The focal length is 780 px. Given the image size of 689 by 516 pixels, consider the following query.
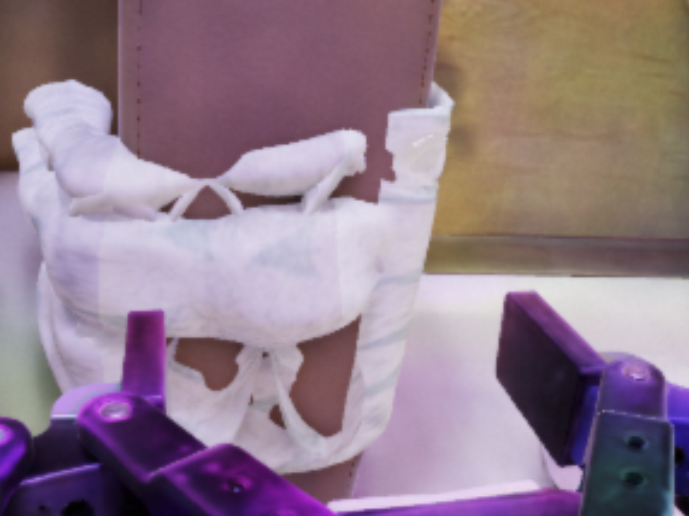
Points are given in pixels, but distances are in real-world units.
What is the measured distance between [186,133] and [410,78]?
0.073 meters

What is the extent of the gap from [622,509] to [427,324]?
0.811 meters

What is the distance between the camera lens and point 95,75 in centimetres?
46.5

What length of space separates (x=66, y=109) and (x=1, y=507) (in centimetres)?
23.2

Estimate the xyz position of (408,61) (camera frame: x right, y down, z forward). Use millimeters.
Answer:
(21, -61, 241)

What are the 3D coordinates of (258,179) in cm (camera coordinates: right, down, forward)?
(-2.6, -2.4, 24.3)

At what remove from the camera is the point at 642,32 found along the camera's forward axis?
102.4 centimetres

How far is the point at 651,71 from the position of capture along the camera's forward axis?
105.5cm

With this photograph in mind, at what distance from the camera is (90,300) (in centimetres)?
25.2

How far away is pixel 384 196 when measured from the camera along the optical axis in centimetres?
26.1

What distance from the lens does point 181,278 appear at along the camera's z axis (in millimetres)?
248

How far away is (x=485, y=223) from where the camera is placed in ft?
3.648

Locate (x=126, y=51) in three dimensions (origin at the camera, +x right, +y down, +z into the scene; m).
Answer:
(-0.064, -0.063, 0.224)

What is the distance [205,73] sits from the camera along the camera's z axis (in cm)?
22.7

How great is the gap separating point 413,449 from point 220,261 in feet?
1.631

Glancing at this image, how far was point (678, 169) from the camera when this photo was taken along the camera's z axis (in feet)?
3.757
